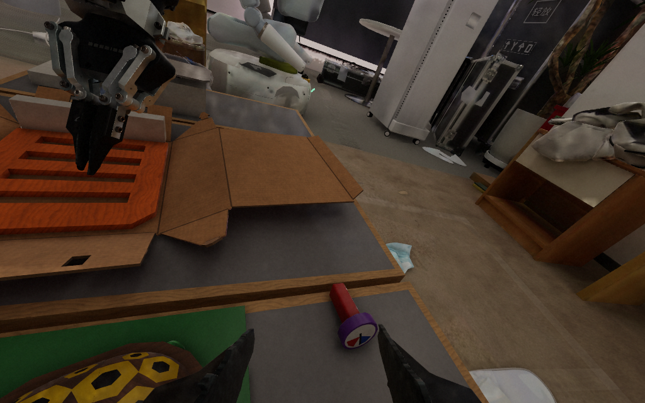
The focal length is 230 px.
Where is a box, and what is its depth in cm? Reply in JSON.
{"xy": [252, 172], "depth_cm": 34.9}
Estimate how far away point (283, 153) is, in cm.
42.4
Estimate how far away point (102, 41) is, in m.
0.201
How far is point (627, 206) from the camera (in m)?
0.844
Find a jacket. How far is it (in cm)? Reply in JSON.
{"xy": [577, 138], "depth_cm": 93.3}
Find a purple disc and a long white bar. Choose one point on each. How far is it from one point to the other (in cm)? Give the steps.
Purple disc: pixel (352, 330), depth: about 21.2 cm
Long white bar: pixel (138, 130), depth: about 37.2 cm
Gap in the image plane: about 39.8 cm
Depth gap = 37.2 - 21.2 = 16.0 cm
Total distance = sqrt(gap in the image plane^2 + depth gap^2) = sqrt(39.8^2 + 16.0^2) = 42.9 cm
